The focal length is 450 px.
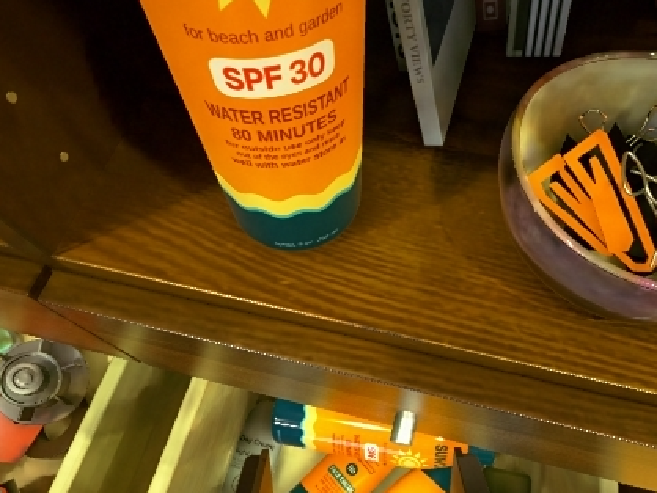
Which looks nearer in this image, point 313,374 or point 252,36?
point 252,36

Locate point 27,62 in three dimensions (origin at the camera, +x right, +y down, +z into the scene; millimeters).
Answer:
(-108, -66, 174)

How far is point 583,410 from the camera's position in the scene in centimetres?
17.1

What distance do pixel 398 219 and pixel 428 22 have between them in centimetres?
7.8

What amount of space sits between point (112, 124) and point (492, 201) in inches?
7.17

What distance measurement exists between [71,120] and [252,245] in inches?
3.58

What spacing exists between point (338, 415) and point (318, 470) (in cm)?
6.7

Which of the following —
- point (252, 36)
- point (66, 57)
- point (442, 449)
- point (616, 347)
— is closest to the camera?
point (252, 36)

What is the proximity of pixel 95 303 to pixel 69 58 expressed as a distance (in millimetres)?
102

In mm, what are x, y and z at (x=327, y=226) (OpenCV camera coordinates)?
(0, -8, 183)

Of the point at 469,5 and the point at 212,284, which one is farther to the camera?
the point at 469,5

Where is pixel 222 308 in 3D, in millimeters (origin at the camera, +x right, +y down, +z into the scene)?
(-46, 28, 201)

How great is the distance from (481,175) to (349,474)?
312 mm

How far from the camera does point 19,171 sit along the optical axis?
179mm

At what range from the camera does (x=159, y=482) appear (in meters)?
0.295

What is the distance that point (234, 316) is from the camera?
0.654 ft

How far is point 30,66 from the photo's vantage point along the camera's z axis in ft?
0.577

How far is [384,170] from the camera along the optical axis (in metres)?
0.215

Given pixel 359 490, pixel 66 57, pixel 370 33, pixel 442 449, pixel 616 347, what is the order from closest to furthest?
pixel 616 347 < pixel 66 57 < pixel 370 33 < pixel 442 449 < pixel 359 490

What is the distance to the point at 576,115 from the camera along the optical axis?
0.203 metres

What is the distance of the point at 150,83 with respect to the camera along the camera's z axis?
9.69 inches

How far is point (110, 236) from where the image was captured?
8.08 inches

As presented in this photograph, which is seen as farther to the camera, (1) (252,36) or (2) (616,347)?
(2) (616,347)
